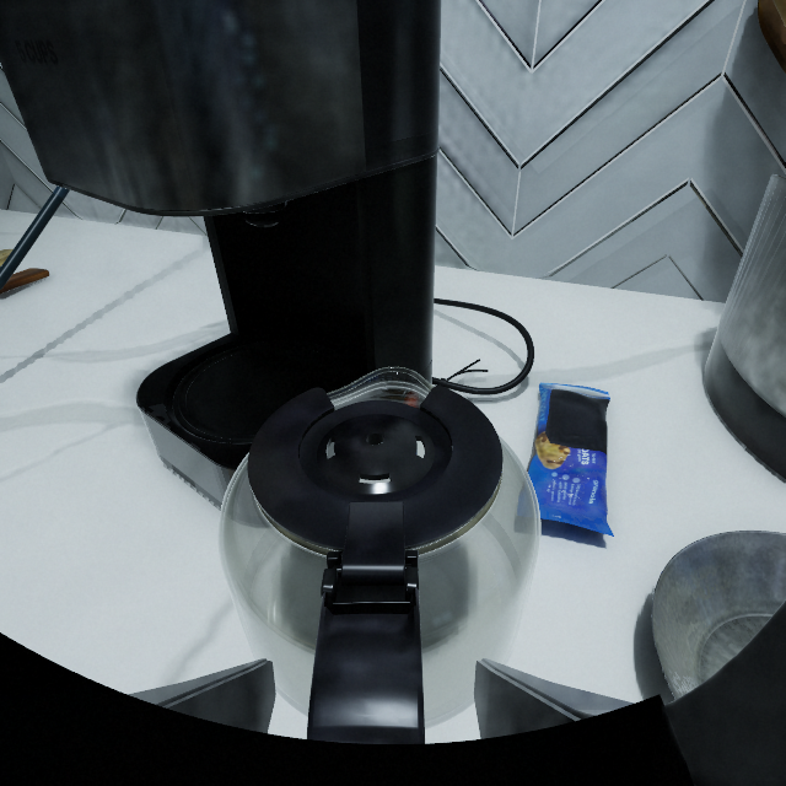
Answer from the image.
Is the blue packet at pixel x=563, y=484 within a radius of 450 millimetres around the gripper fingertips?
yes
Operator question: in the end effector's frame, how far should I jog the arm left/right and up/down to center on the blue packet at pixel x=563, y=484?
right: 100 millimetres, down: 44 millimetres
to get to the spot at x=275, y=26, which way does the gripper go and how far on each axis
left: 34 millimetres, up: 159 millimetres, forward: 109 millimetres
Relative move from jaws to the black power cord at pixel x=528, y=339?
right: 106 millimetres, up: 9 millimetres, forward: 284 millimetres
